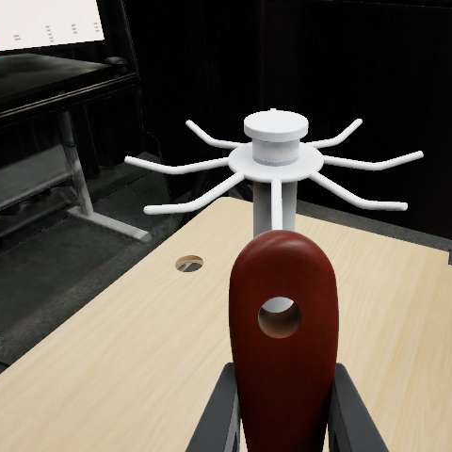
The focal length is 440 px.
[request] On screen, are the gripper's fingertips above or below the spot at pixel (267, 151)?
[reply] below
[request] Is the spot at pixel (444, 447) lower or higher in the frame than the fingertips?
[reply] lower
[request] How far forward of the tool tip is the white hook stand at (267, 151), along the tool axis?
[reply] approximately 8.6 centimeters
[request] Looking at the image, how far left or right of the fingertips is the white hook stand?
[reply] 0.5 centimeters left
